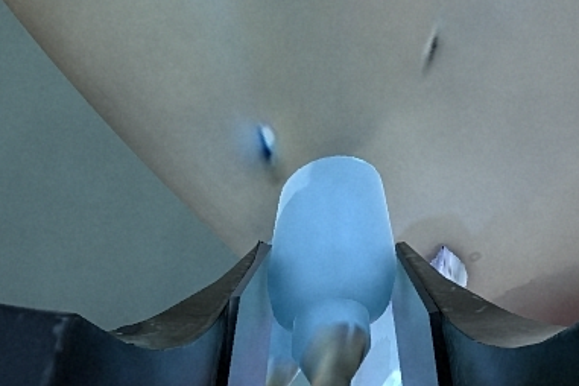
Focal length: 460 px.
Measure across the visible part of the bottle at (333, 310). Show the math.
Physical size ≈ 3.0 cm
Edges: (270, 301), (378, 317)
Size in the image = √((378 - 270)² + (317 - 301)²) = 109 px
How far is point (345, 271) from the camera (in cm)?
11.4
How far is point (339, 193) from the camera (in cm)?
14.2
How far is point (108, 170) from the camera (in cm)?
19.4
